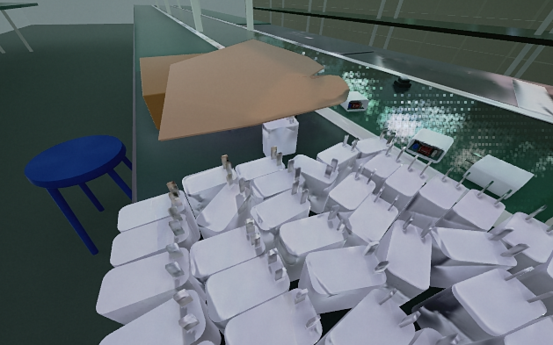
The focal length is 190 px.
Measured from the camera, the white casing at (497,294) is twelve centimetres away.
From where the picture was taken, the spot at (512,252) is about thirteen centimetres away.
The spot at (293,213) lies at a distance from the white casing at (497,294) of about fourteen centimetres.
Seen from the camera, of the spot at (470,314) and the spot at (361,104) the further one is the spot at (361,104).
